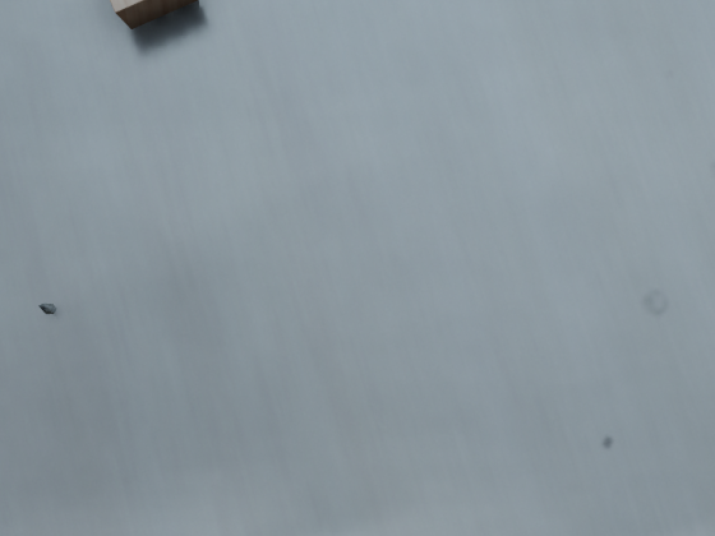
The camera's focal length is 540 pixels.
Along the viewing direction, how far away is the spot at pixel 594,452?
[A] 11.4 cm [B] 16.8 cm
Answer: [A]
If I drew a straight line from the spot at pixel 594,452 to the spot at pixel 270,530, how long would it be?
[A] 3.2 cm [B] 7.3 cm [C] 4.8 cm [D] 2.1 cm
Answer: [B]
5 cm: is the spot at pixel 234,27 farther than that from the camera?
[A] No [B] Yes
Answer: [B]
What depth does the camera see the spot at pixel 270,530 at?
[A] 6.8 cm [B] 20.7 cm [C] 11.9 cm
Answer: [C]
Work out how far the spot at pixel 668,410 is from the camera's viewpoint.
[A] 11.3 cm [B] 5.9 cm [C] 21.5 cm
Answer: [A]
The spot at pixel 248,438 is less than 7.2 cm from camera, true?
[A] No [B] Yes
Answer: [A]
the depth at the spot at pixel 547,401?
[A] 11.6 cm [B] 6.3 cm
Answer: [A]
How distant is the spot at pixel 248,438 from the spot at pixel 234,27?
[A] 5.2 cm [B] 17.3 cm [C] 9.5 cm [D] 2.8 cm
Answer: [C]
